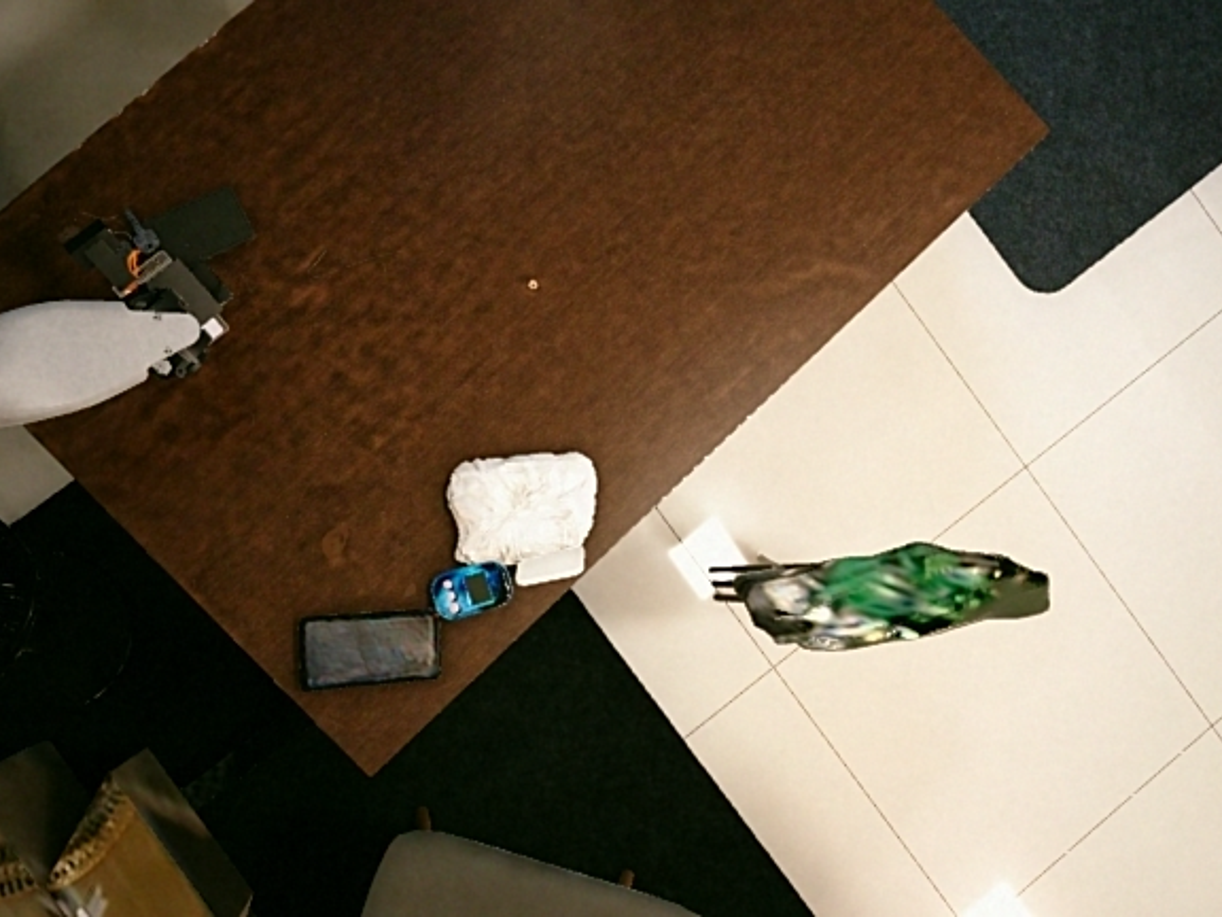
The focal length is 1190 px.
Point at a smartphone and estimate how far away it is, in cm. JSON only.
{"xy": [359, 637], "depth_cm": 129.2}
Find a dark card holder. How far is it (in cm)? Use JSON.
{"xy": [228, 226], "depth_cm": 130.6}
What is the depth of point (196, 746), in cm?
196.7
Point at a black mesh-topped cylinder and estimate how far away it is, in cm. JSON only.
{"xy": [26, 618], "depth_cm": 140.4}
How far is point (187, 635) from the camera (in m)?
1.976
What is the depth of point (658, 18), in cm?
140.1
